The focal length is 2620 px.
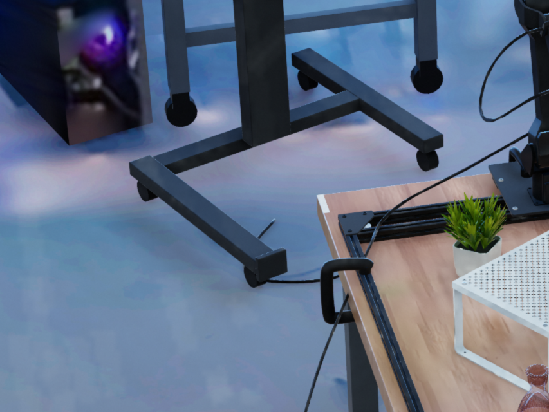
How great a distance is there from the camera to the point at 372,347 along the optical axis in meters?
4.308

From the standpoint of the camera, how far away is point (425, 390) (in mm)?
4190

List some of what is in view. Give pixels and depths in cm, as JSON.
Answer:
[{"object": "green potted plant", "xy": [481, 244], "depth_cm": 446.4}, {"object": "translucent glass container", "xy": [536, 398], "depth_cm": 406.7}, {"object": "white perforated metal shelf", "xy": [501, 304], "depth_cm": 414.6}]

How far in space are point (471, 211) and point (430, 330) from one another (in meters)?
0.226

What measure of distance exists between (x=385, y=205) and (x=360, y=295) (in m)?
0.306

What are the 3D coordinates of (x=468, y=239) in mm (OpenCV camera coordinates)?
(328, 57, 4413)

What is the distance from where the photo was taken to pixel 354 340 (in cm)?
482.6

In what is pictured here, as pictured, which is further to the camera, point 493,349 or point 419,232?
point 419,232

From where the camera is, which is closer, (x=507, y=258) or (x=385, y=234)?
(x=507, y=258)

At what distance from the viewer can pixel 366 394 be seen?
16.042ft

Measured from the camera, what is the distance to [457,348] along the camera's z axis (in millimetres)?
4277

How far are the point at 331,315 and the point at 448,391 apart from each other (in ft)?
1.239

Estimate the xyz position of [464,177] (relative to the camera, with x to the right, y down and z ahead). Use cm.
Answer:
(34.7, -5.1, 478.3)

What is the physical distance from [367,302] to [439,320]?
0.136 metres

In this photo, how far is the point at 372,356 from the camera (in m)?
4.298

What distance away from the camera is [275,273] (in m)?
5.867

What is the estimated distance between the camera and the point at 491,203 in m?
4.449
